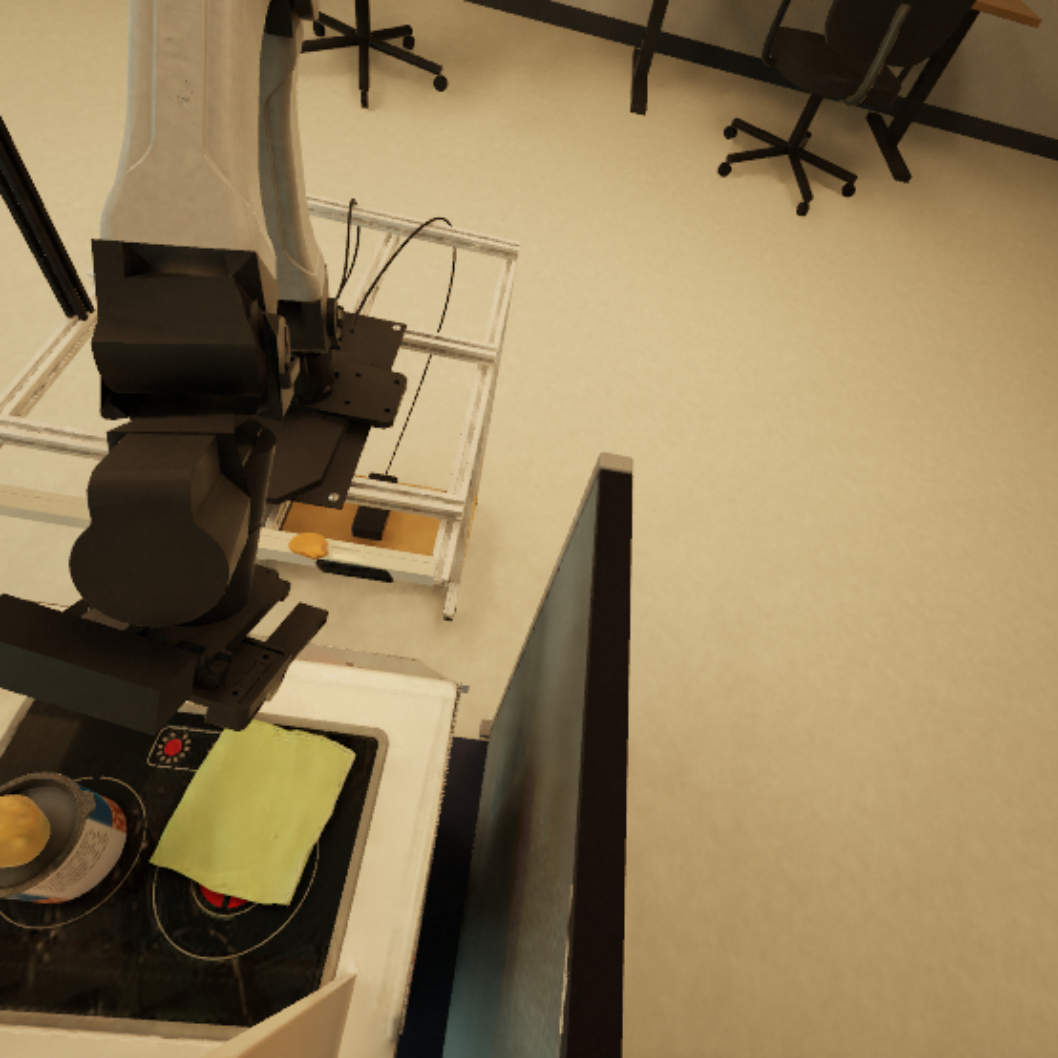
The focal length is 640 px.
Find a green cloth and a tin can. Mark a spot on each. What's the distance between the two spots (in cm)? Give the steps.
Green cloth: pixel (277, 808), depth ≈ 48.2 cm
Tin can: pixel (96, 866), depth ≈ 42.6 cm
Gap in the image plane ≈ 9.5 cm
Depth gap = 48.2 − 42.6 = 5.6 cm
Total distance = √(gap in the image plane² + depth gap²) = √(9.5² + 5.6²) = 11.0 cm
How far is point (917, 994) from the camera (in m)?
1.086
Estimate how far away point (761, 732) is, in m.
1.301
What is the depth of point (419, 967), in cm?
96.9
